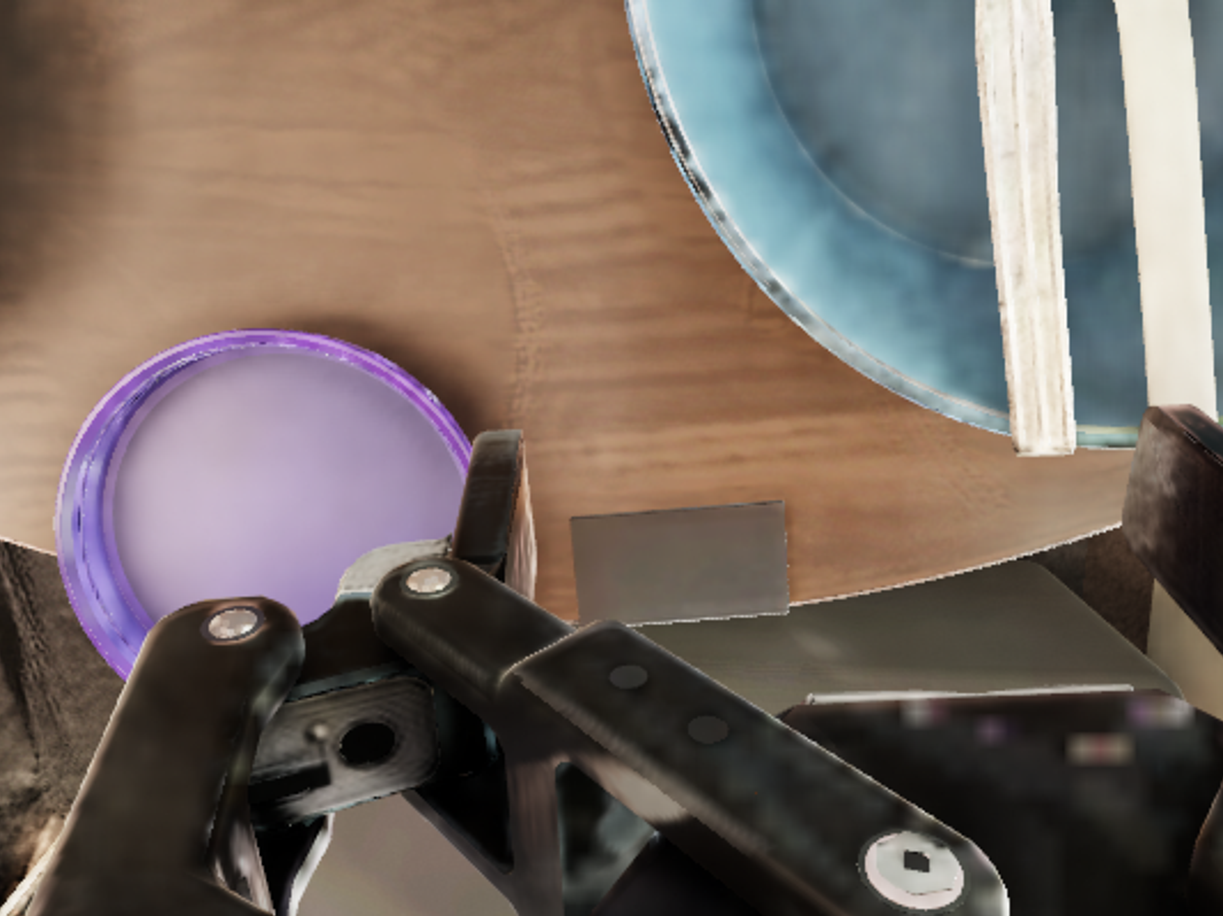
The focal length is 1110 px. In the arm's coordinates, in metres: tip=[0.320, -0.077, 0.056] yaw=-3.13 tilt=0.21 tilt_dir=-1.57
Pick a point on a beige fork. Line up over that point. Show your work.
Beige fork: at (1013, 28)
Where the gripper would land: (746, 358)
Error right in the image ≈ 0.042 m
Error up in the image ≈ 0.063 m
Image right, in the arm's axes = (cos(yaw), sin(yaw)) = (cos(-3.13), sin(-3.13)) = (-1.000, -0.012)
Image up, in the arm's axes = (-sin(yaw), cos(yaw)) = (0.012, -1.000)
Move = error right · image right + error up · image up = 0.042 · (-1.000, -0.012) + 0.063 · (0.012, -1.000) = (-0.041, -0.064) m
Goal = tip + move = (0.320, -0.077) + (-0.041, -0.064) = (0.279, -0.141) m
Length of the move = √((-0.041)² + (-0.064)²) = 0.076 m
Lined up before moving (within 0.02 m)? 0.076 ≥ 0.02, so no
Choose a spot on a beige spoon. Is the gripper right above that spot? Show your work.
Beige spoon: at (1146, 88)
Where the gripper would land: (746, 358)
Error right in the image ≈ 0.065 m
Error up in the image ≈ 0.052 m
Image right, in the arm's axes = (cos(yaw), sin(yaw)) = (cos(-3.13), sin(-3.13)) = (-1.000, -0.012)
Image up, in the arm's axes = (-sin(yaw), cos(yaw)) = (0.012, -1.000)
Move = error right · image right + error up · image up = 0.065 · (-1.000, -0.012) + 0.052 · (0.012, -1.000) = (-0.064, -0.053) m
Goal = tip + move = (0.320, -0.077) + (-0.064, -0.053) = (0.256, -0.130) m
Length of the move = √((-0.064)² + (-0.053)²) = 0.083 m
Lined up (within 0.02 m)? 0.083 ≥ 0.02, so no
